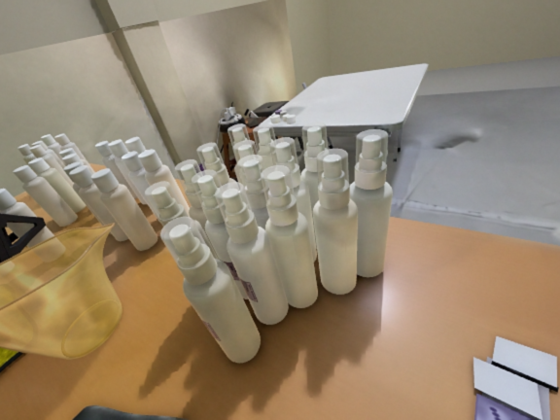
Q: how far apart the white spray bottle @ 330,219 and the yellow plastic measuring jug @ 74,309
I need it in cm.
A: 24.8 cm
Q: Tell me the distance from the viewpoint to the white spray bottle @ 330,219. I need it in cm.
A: 20.3 cm
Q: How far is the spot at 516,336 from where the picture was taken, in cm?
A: 21.6 cm
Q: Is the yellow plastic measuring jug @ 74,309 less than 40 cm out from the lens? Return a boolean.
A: true
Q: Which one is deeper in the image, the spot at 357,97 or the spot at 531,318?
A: the spot at 357,97
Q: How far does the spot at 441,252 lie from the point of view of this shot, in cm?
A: 28.8 cm
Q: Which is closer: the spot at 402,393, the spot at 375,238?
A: the spot at 402,393
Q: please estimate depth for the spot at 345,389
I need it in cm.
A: 20.0 cm
